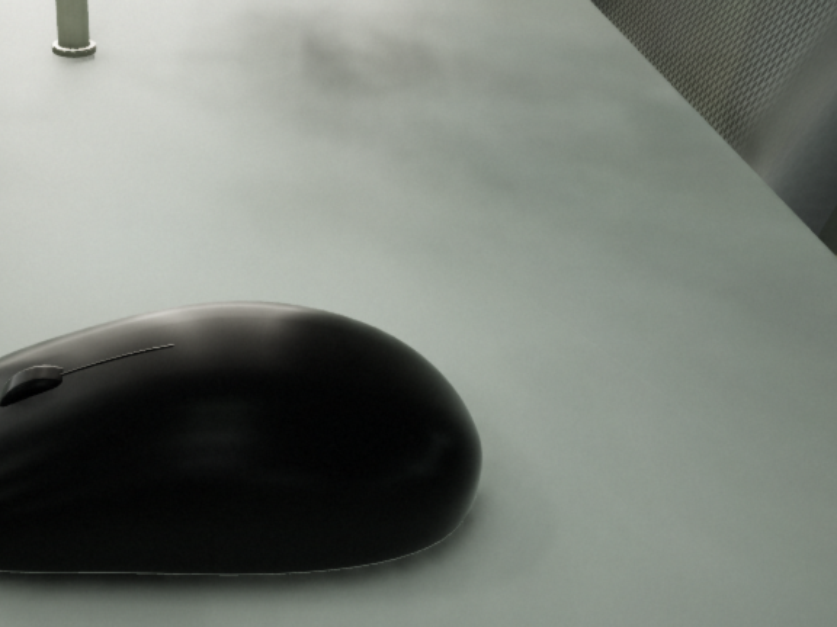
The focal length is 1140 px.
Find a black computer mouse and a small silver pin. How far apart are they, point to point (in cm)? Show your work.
Black computer mouse: at (58, 427), depth: about 20.9 cm
Small silver pin: at (67, 9), depth: about 45.1 cm
Gap in the image plane: about 14.8 cm
Depth gap = 45.1 - 20.9 = 24.2 cm
Total distance = sqrt(gap in the image plane^2 + depth gap^2) = sqrt(14.8^2 + 24.2^2) = 28.4 cm
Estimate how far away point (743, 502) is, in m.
0.242
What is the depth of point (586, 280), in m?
0.322
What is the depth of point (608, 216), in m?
0.358
